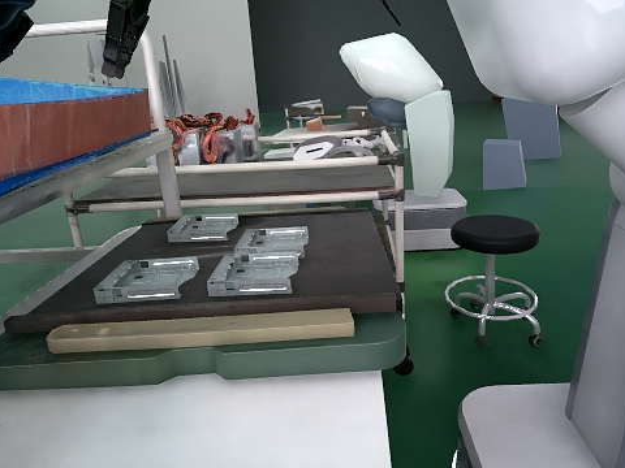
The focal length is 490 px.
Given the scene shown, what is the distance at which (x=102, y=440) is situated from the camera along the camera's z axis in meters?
0.505

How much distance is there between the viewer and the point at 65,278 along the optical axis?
935 millimetres

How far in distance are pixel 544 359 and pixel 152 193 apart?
5.153ft

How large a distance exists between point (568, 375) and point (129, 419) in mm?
1660

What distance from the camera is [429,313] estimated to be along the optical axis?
7.306 feet

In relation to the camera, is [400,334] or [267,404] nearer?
[267,404]

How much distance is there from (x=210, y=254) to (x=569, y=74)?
623 mm

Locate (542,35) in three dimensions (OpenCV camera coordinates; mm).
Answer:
(264, -228, 552)

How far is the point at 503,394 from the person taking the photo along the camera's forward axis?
106.2cm

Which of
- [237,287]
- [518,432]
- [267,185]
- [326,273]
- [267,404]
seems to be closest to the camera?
[267,404]

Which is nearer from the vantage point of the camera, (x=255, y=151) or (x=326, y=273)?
(x=326, y=273)

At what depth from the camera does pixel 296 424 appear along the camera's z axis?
0.504 m

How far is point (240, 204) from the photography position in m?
1.644

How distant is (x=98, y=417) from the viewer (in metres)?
0.539

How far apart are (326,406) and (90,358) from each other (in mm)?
284

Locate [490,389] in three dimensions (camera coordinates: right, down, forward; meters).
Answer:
(0.399, 0.349, 1.082)

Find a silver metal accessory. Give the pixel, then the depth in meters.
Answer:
[210, 224], 1.065 meters

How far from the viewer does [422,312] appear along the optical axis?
2.243 m
